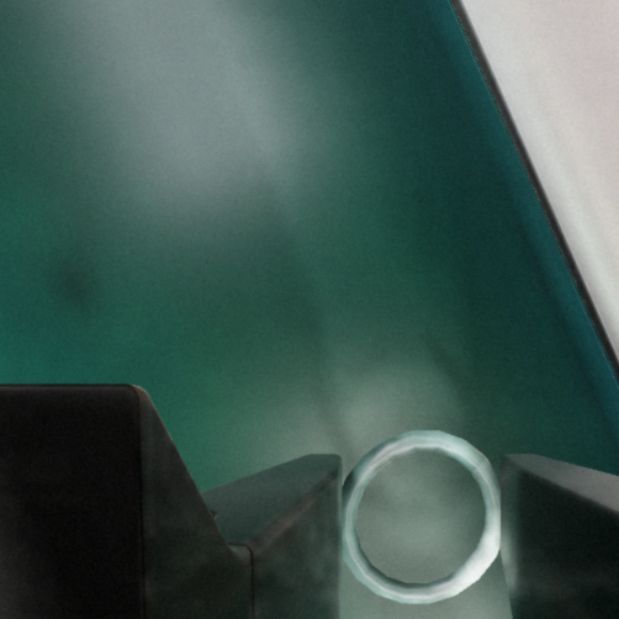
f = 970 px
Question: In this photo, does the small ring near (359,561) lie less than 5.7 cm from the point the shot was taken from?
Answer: nope

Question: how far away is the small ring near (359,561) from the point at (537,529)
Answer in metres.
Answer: 0.03 m

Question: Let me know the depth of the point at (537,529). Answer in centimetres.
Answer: 9 cm

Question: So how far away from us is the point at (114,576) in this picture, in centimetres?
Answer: 4 cm

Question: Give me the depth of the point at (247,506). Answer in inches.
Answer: 3 in

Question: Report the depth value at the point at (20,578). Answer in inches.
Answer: 2 in

